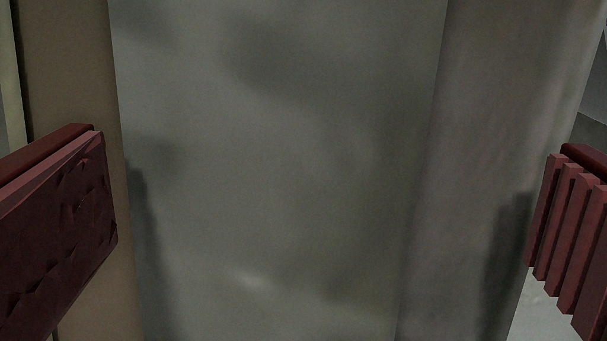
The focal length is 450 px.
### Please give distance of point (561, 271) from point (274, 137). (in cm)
Approx. 5.1 cm.

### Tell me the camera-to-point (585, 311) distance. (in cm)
Approx. 6.1 cm.

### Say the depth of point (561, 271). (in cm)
Approx. 6.7 cm.

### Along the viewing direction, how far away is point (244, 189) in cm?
Approx. 8.7 cm.

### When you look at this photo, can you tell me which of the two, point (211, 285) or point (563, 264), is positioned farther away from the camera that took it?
Point (211, 285).

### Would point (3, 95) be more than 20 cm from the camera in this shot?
No.

